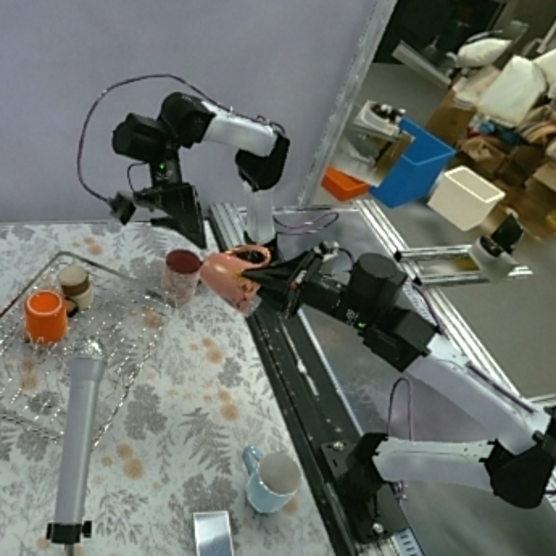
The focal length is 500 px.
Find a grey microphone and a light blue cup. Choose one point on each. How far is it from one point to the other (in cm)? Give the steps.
Grey microphone: at (86, 348), depth ~ 61.0 cm
Light blue cup: at (286, 473), depth ~ 94.1 cm
Offset in the image plane ~ 40.2 cm
Depth offset = 94.1 - 61.0 = 33.1 cm
Distance = sqrt(offset in the image plane**2 + depth offset**2) = sqrt(40.2**2 + 33.1**2) = 52.1 cm
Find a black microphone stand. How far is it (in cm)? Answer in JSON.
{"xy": [60, 534], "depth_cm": 53.1}
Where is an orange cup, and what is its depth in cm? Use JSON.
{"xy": [50, 323], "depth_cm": 104.0}
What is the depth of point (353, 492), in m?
0.957
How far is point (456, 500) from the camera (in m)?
1.036
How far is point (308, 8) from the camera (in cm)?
120.5
